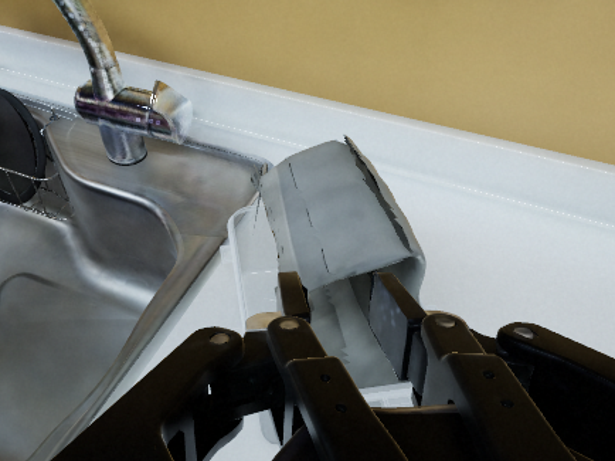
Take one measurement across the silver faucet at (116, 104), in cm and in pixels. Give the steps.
Actual size ≈ 11.6 cm
Endpoints: (92, 68), (147, 150)
Size in the image = √((147 − 92)² + (150 − 68)²) = 99 px
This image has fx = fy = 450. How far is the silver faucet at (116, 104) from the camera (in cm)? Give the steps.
Depth = focal length × actual size / size in the image = 450 × 11.6 / 99 = 52.7 cm
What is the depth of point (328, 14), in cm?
47.5
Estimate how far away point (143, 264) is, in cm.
62.2
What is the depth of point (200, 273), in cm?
42.3
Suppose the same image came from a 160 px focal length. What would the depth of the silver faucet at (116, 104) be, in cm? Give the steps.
Depth = focal length × actual size / size in the image = 160 × 11.6 / 99 = 18.7 cm
